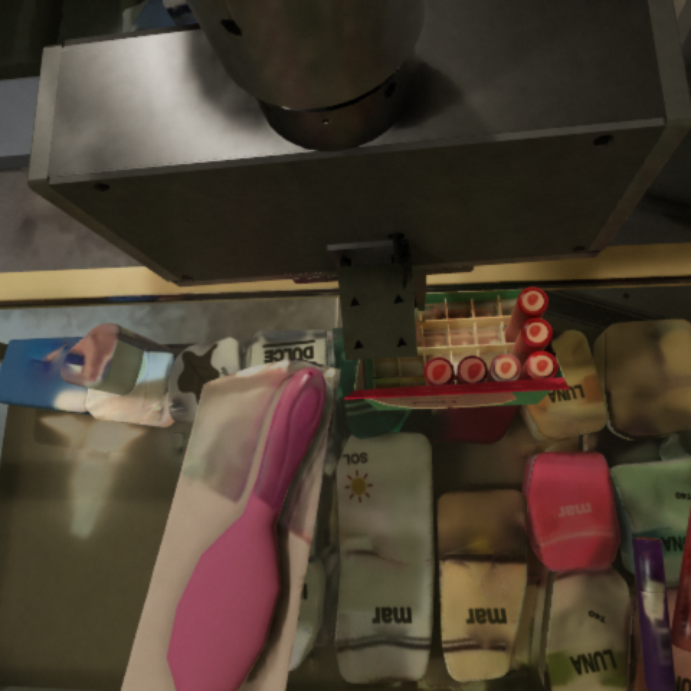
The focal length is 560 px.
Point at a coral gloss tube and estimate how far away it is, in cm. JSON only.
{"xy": [690, 612], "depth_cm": 33.3}
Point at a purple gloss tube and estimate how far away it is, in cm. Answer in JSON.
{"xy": [657, 631], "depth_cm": 33.2}
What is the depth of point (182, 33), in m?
0.149
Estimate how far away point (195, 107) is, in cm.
14.4
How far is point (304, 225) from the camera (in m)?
0.172
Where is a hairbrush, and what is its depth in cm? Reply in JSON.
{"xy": [229, 527], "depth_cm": 37.5}
